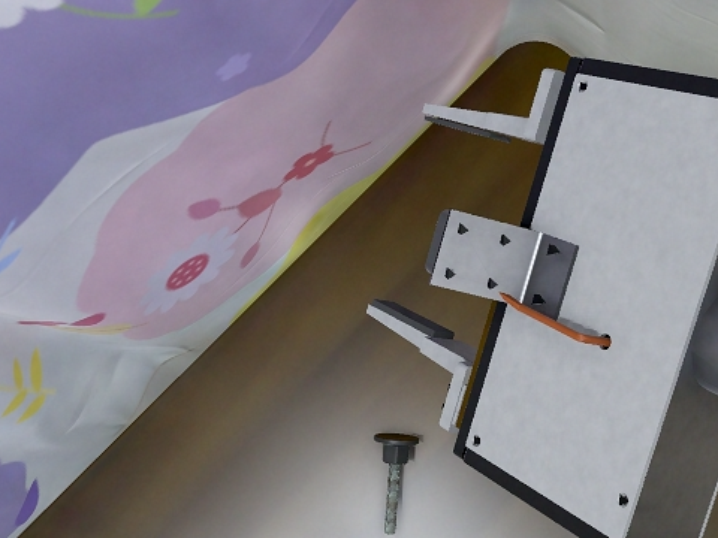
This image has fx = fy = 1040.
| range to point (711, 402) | 33 centimetres |
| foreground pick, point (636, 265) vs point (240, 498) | point (636, 265) |
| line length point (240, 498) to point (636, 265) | 67 centimetres |
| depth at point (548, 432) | 35 centimetres |
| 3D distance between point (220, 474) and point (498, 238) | 64 centimetres |
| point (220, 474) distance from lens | 94 centimetres |
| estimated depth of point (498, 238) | 36 centimetres |
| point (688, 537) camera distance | 35 centimetres |
